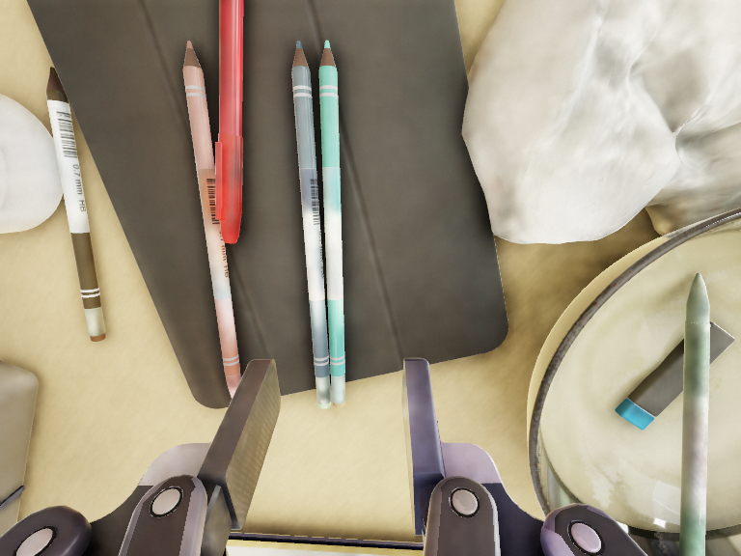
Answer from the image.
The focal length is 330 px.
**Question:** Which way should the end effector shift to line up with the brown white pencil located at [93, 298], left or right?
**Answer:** left

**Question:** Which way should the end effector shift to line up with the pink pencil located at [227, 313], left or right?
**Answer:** left

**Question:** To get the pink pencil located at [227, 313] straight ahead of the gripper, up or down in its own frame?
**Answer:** down

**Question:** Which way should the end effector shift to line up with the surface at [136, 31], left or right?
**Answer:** left

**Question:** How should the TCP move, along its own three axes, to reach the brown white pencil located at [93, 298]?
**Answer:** left: 15.3 cm / down: 1.9 cm / forward: 8.7 cm

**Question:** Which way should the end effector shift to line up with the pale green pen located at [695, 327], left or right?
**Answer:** right

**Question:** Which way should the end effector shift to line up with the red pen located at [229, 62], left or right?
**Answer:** left

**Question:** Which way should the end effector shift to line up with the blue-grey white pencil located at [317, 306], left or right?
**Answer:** left

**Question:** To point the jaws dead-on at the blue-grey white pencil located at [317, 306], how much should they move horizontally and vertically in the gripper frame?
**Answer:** left: 1.8 cm / down: 1.4 cm

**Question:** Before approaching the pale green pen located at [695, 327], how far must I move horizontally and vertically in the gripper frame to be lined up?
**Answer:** right: 17.4 cm / down: 1.9 cm

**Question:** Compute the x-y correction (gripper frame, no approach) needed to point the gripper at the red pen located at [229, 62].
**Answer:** left: 5.4 cm / up: 9.9 cm

